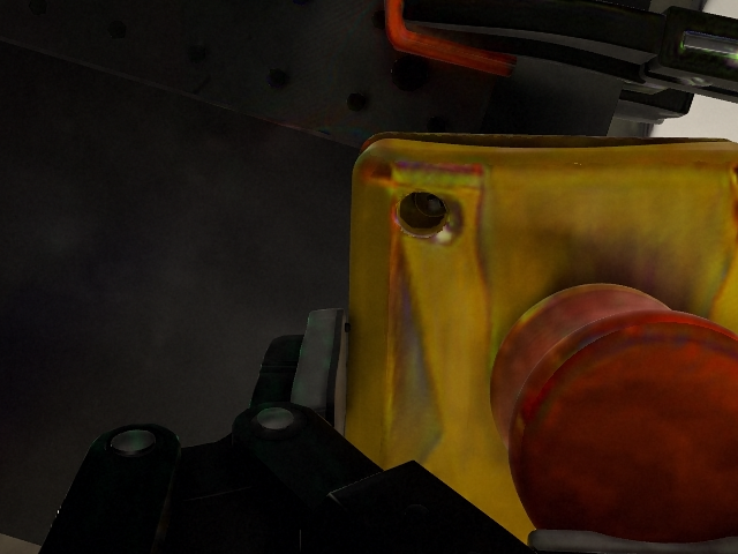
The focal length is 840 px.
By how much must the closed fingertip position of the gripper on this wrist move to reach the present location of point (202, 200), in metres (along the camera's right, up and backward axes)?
(-0.089, 0.037, -0.104)

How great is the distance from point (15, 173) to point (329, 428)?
0.663 ft

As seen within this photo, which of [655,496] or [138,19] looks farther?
[138,19]

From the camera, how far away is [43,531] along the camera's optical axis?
0.287 meters

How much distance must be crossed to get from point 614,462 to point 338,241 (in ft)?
0.570

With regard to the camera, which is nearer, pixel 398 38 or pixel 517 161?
pixel 517 161

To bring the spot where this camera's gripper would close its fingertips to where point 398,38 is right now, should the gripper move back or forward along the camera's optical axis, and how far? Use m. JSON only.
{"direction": "forward", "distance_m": 0.074}

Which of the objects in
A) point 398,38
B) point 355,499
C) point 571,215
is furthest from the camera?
point 398,38

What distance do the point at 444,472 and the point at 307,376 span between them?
0.036m

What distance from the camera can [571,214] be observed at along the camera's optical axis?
0.468 ft

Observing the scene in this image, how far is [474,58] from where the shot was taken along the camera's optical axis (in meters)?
0.242

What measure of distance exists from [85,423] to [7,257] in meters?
0.061

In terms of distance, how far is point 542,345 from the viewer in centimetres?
12.3

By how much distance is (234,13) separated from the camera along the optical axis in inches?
9.98

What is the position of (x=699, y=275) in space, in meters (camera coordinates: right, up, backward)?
(0.056, 0.000, -0.144)

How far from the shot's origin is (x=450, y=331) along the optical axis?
145 millimetres

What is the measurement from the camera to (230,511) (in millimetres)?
109

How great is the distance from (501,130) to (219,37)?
0.092 meters

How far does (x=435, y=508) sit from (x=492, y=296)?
0.195 feet

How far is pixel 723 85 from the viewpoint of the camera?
23.0 cm

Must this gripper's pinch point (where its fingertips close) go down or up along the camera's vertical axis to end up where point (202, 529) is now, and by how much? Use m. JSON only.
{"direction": "down", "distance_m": 0.020}

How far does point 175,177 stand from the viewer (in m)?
0.272

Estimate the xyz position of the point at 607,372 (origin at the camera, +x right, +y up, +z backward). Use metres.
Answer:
(0.030, -0.012, -0.108)

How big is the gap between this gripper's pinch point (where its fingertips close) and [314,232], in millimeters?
120

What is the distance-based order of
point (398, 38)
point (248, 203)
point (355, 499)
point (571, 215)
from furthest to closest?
point (248, 203) → point (398, 38) → point (571, 215) → point (355, 499)

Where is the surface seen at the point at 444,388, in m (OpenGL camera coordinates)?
(0.013, -0.019, -0.146)

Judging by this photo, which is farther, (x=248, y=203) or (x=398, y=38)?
(x=248, y=203)
